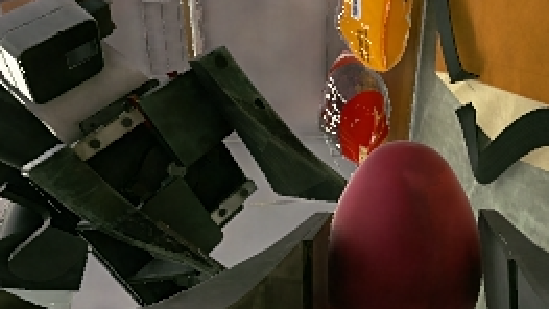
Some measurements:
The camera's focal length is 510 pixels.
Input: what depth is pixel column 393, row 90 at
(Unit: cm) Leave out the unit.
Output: 64.6
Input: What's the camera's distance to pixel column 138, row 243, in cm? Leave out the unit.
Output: 26.7
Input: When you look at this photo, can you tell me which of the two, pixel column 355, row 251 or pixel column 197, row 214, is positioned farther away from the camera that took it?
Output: pixel column 197, row 214
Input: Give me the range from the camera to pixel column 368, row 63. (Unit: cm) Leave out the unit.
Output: 54.7
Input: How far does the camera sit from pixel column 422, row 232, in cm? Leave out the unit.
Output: 11.3
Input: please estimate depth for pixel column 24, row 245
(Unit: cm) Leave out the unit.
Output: 39.3
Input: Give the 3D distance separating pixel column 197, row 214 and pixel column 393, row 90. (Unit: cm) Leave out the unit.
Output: 39.5
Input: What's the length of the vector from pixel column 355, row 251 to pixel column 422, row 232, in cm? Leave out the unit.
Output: 1.9
